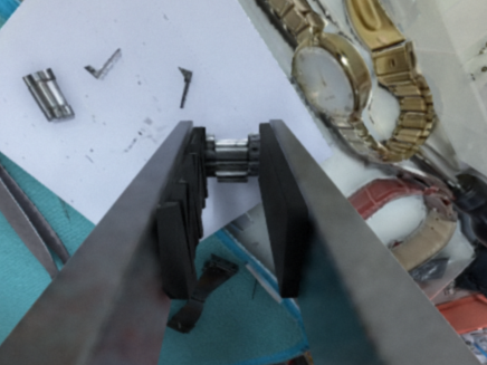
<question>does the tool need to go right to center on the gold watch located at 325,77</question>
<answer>yes</answer>
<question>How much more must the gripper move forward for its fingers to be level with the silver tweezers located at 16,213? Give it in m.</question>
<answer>Roughly 0.037 meters ahead of the tips.</answer>
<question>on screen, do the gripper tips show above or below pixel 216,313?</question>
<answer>In the photo, the gripper tips are above pixel 216,313.</answer>
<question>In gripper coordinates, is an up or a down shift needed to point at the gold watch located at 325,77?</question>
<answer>Shift up.</answer>
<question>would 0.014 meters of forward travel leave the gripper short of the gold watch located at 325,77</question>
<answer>yes</answer>
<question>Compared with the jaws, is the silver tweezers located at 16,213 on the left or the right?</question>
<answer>left</answer>
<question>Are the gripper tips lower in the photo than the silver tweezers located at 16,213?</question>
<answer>No.</answer>
